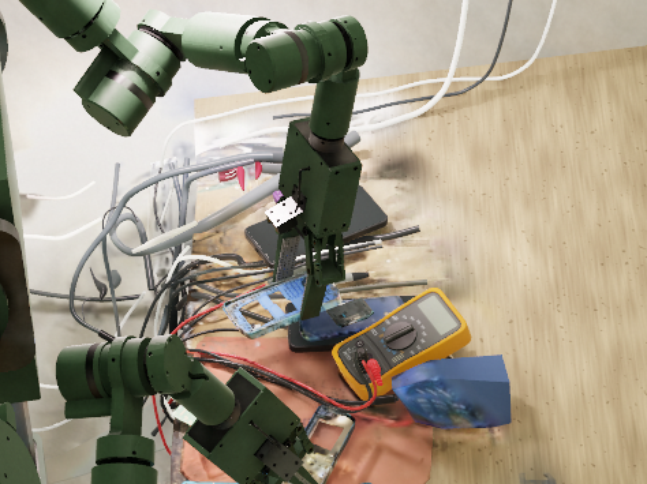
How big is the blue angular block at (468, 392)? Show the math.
Physical size ≈ 12.3 cm
Endpoints: (398, 398), (510, 390)
Apparent size = √((510 - 398)² + (398 - 390)²) = 112 px
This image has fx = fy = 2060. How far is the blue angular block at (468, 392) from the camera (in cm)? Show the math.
Depth = focal length · physical size / apparent size = 2060 · 12.3 / 112 = 226.2 cm
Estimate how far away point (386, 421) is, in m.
2.309
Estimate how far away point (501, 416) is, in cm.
229.5
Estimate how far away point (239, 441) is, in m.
2.056
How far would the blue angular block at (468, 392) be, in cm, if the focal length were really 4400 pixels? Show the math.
Depth = focal length · physical size / apparent size = 4400 · 12.3 / 112 = 483.2 cm
